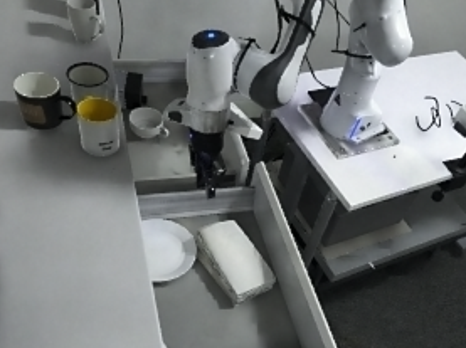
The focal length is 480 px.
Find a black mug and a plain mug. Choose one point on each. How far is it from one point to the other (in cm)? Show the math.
Black mug: pixel (37, 111), depth ≈ 103.9 cm
Plain mug: pixel (84, 5), depth ≈ 128.1 cm
Difference in the image plane ≈ 35.3 cm
Depth difference = 128.1 - 103.9 = 24.2 cm
Distance = √(difference in the image plane² + depth difference²) = √(35.3² + 24.2²) = 42.8 cm
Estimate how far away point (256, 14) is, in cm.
221.7
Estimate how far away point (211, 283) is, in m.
1.162
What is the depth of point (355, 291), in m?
2.119
